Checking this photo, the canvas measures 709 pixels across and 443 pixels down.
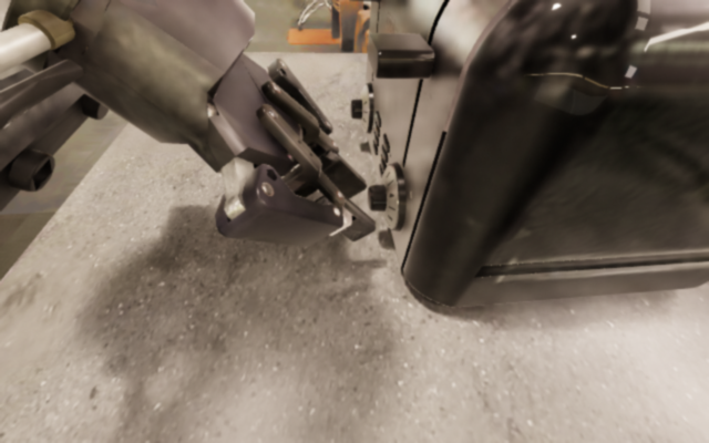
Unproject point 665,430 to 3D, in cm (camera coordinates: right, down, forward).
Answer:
(18.0, 12.1, 16.0)

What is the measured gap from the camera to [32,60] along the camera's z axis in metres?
0.09

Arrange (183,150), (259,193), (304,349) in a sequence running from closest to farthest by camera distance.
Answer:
(259,193)
(304,349)
(183,150)

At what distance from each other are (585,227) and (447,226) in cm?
6.2

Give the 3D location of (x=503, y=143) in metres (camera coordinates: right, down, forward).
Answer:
(0.054, -0.028, 0.101)

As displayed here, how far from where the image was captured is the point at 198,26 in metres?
0.10

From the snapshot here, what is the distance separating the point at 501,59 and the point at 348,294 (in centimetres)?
16.8

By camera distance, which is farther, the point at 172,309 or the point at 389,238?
the point at 389,238

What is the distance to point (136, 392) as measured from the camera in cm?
16.1

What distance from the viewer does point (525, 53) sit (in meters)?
0.09

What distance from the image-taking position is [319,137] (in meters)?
0.18

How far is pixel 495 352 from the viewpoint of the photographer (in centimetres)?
18.5

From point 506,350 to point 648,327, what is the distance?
113 mm

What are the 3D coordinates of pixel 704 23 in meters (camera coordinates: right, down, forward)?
(0.097, -0.055, 0.077)

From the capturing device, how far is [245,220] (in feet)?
0.36

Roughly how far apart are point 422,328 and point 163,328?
176 millimetres

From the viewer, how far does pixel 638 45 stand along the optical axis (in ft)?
0.25

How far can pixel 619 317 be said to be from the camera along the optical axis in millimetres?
206

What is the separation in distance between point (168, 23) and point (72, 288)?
0.701 ft

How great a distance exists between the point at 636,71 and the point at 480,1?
0.183 feet

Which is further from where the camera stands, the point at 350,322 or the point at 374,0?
the point at 374,0

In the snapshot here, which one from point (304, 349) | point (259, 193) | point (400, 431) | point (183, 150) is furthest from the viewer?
point (183, 150)

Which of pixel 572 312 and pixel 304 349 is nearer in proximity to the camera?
pixel 304 349
